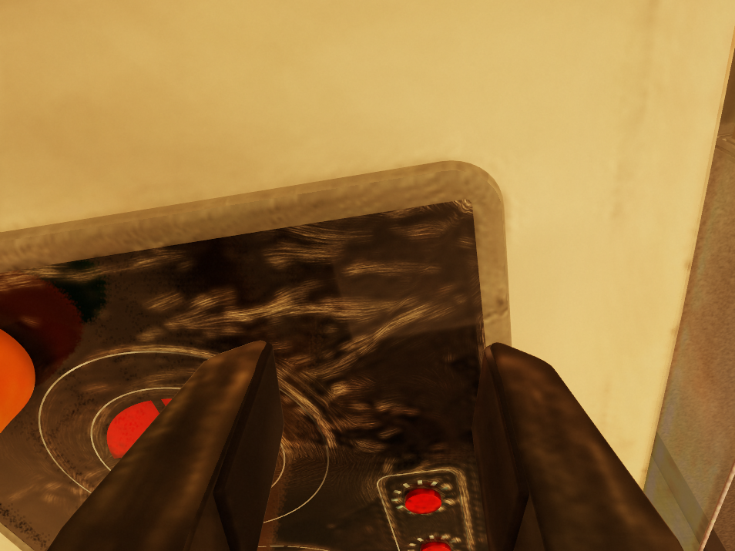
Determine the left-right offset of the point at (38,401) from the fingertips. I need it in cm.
10.0 to the left
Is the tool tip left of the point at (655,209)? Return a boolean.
True
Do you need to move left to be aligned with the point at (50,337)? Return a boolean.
True
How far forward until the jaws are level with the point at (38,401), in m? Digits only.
0.030
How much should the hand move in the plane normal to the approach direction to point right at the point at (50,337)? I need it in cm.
8.7 to the left / 1.3 down
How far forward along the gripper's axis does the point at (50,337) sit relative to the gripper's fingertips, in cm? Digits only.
2.9
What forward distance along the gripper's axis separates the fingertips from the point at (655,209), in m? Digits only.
0.033
